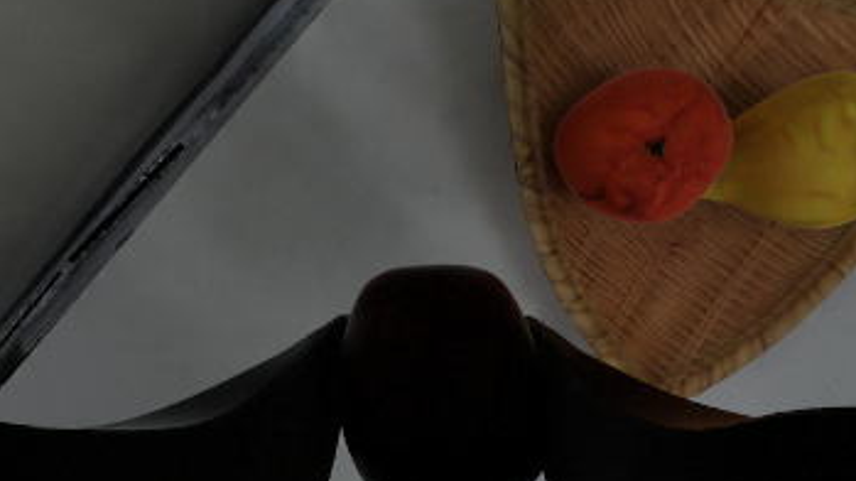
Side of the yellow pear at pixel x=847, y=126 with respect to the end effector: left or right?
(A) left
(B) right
B
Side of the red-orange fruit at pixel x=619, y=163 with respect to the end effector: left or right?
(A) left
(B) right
B
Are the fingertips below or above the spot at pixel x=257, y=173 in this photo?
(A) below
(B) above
A
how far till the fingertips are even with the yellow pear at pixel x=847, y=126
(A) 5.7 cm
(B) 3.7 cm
A
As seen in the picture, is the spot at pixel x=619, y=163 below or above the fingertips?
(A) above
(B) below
A
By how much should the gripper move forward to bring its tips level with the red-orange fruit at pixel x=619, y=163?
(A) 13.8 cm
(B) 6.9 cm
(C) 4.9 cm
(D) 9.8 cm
C
